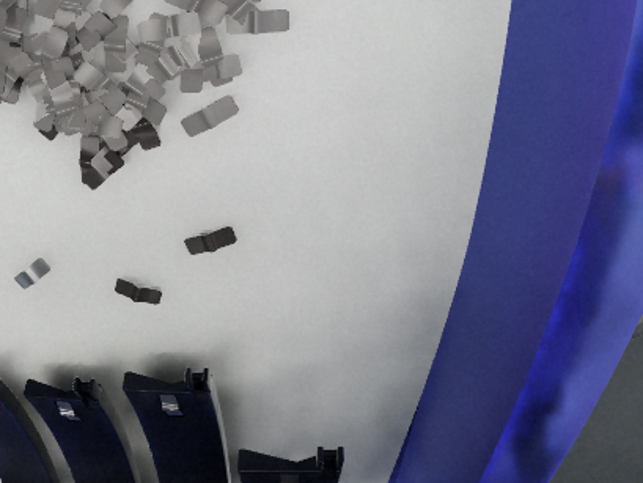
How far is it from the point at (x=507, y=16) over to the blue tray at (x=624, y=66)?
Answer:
2.5 cm.
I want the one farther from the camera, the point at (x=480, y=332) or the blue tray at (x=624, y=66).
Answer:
The point at (x=480, y=332).
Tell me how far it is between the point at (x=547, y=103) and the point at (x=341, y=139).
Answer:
3.4 cm.
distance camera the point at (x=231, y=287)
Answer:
10.3 cm.
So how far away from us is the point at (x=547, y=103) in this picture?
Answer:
7.2 cm.
